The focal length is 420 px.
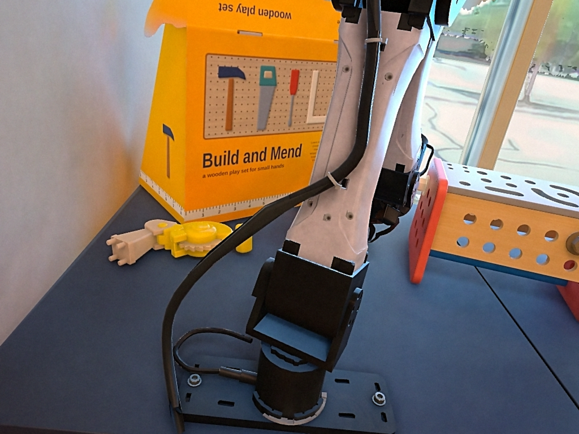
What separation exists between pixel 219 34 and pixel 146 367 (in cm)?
43.2

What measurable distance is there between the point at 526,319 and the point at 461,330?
0.11 metres

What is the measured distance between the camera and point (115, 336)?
44.5 centimetres

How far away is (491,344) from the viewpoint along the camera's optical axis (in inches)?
20.25

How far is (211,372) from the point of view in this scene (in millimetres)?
390

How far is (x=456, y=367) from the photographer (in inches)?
18.53

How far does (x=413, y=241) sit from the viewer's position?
68.1cm

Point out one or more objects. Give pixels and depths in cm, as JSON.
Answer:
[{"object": "yellow beige toy", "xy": [167, 235], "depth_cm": 59.2}]

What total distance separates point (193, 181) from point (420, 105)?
1.164ft

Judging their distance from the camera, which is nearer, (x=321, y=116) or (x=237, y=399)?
(x=237, y=399)

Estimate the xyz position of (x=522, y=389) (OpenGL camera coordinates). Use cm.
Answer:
(25.2, -18.7, -45.2)

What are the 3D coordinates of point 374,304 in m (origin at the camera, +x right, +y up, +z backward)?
(0.113, -0.117, -0.558)

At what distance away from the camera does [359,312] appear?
53.7 centimetres

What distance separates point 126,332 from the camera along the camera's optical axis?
1.483 ft

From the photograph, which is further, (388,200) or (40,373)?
(388,200)

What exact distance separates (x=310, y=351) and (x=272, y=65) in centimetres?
46.0

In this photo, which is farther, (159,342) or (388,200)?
(388,200)

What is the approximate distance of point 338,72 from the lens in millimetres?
317
